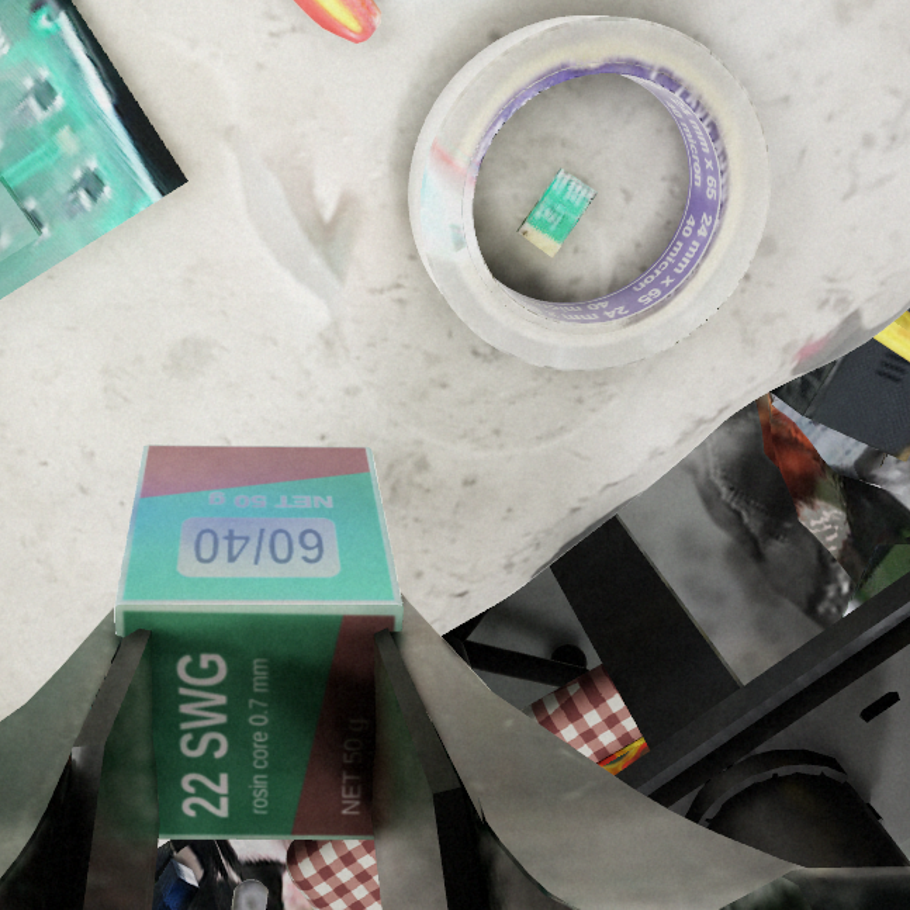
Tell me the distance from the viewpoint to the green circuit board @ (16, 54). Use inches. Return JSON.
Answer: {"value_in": 13.0}
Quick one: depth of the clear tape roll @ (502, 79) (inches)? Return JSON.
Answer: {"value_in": 12.7}
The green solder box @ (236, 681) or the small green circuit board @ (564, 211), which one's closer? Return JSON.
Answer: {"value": "green solder box"}
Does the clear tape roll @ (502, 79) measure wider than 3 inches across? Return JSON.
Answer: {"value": true}
